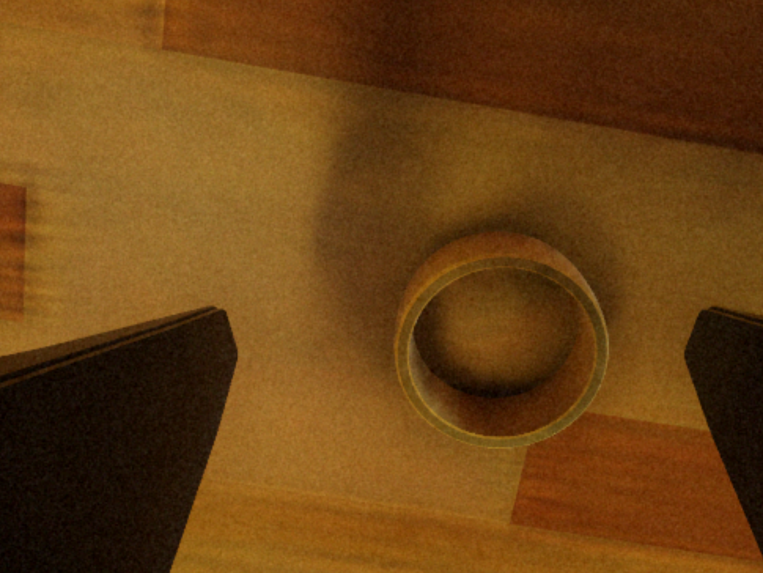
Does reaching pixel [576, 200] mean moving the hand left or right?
right
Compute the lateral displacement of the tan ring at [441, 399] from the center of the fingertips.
0.003 metres left
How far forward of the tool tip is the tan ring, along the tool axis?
0.009 metres
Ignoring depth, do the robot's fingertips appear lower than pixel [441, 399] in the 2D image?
no
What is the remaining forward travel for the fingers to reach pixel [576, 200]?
0.033 metres
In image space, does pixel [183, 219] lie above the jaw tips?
yes
